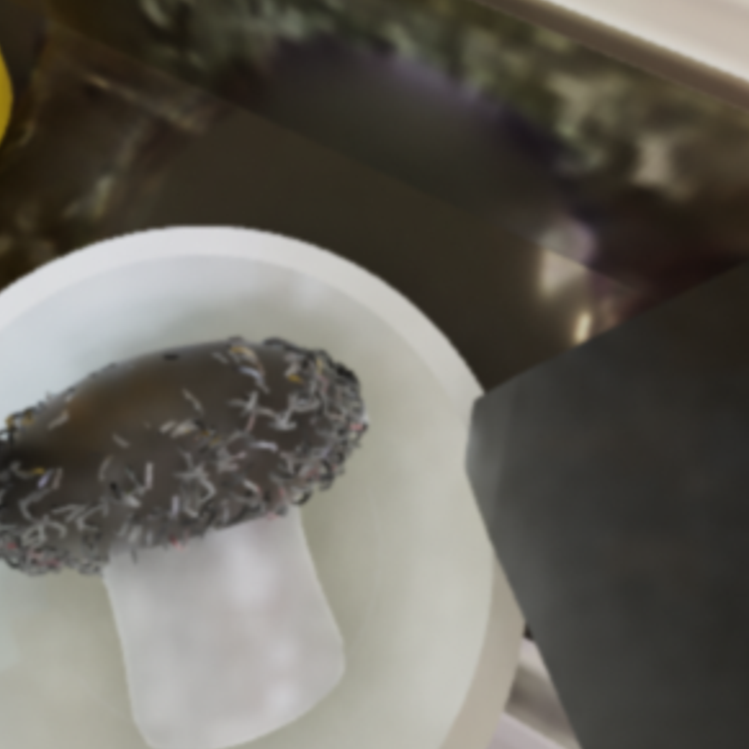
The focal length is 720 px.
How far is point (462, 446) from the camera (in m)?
0.110
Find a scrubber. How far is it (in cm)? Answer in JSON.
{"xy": [104, 459], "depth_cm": 8.8}
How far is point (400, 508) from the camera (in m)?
0.128
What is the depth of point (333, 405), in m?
0.104
